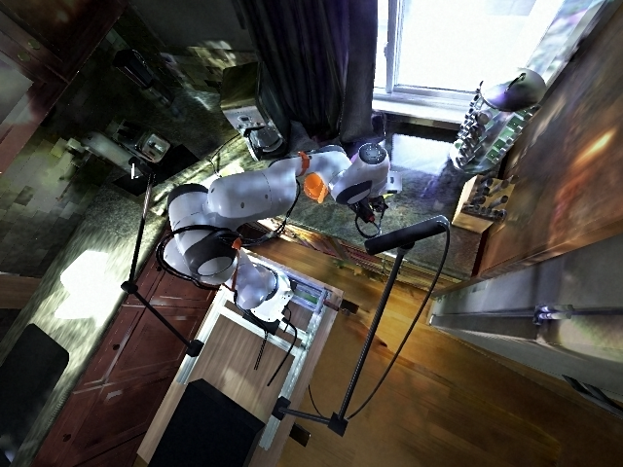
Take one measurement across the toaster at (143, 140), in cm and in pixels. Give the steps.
True size ≈ 18.3 cm
Edge pixels: (135, 153), (153, 127)
Apparent size = sqrt((153 - 135)^2 + (153 - 127)^2) = 32 px
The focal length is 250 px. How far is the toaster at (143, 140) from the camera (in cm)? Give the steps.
Distance from the camera = focal length * true size / apparent size = 250 * 18.3 / 32 = 143.0 cm
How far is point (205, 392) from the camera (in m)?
1.032
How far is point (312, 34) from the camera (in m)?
0.859
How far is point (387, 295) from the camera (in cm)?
61.9
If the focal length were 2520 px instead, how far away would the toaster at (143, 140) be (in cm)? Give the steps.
Distance from the camera = focal length * true size / apparent size = 2520 * 18.3 / 32 = 1441.1 cm
